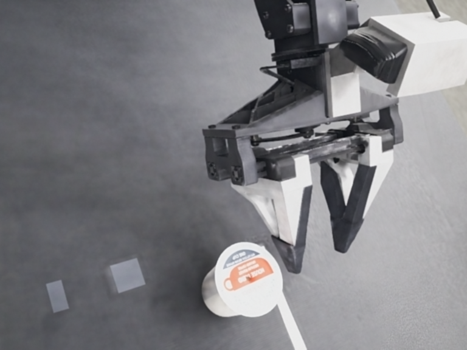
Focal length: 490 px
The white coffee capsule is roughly 57 millimetres across.
